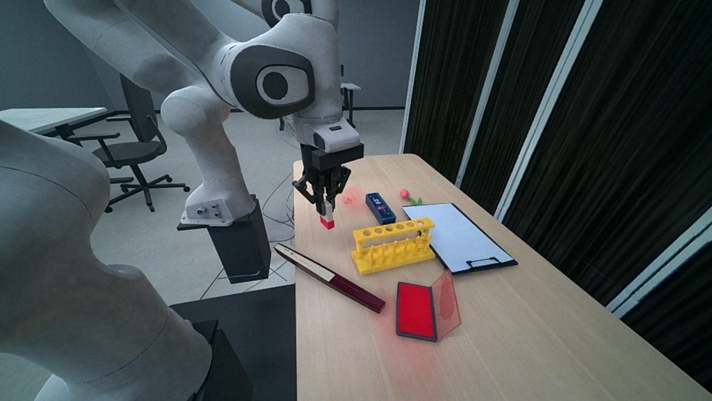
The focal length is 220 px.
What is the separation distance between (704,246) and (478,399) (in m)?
0.77

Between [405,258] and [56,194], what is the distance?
590 millimetres

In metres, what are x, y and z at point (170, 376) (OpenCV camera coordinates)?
(-0.271, 0.257, 0.326)

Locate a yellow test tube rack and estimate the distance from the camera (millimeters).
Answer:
(375,260), 595 millimeters

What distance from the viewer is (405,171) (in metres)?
1.10

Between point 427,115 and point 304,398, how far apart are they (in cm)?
147.7

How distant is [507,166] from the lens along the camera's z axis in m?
1.12

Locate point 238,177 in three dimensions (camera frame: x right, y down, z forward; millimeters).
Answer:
(-372, -72, 711)

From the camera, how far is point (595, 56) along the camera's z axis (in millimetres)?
738

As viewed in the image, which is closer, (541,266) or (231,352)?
(231,352)

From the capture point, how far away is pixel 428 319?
0.47m

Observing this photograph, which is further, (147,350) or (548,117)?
(548,117)

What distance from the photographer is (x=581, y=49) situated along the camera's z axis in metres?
0.77

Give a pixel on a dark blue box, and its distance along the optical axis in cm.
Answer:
[383, 214], 72.8 cm

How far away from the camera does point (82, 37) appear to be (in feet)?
1.51

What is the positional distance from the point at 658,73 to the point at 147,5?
115.5cm

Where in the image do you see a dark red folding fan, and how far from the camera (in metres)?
(343, 287), 0.519 metres

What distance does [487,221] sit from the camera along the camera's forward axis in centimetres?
78.2

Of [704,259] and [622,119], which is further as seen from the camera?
[622,119]

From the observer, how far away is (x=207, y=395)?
1.242ft
